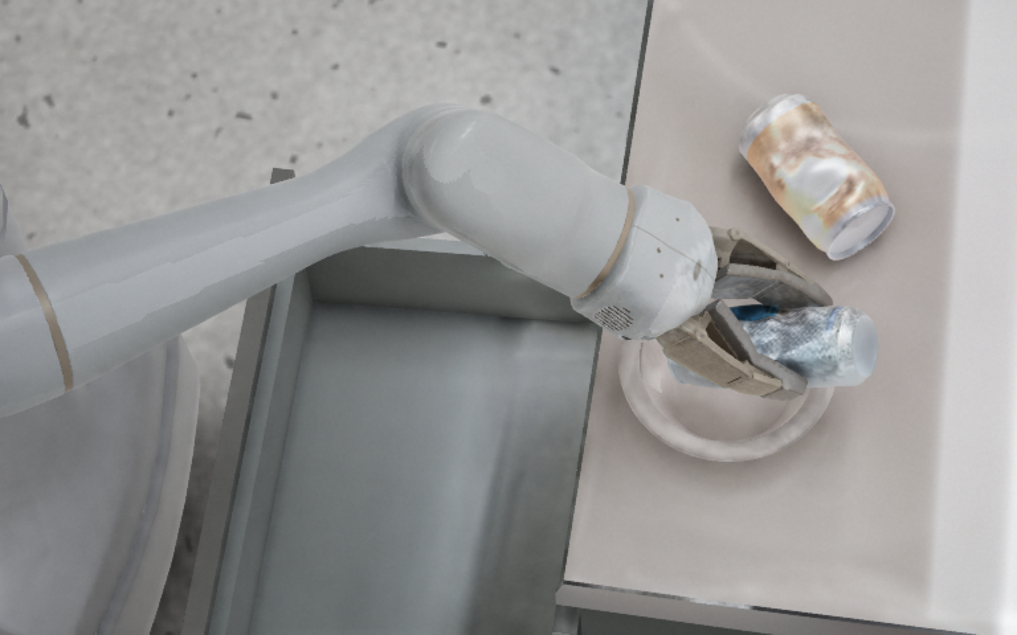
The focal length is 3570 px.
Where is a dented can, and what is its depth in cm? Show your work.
Pixel: (780, 146)
Edge pixels: (758, 107), (871, 242)
Size in pixels = √((871 - 758)² + (242 - 107)²) = 176 px
True size ≈ 12.1 cm
Depth = focal length · true size / size in pixels = 3570 · 12.1 / 176 = 245.4 cm
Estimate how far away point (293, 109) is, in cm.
350.8
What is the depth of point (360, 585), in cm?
311.5
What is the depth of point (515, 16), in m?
3.545
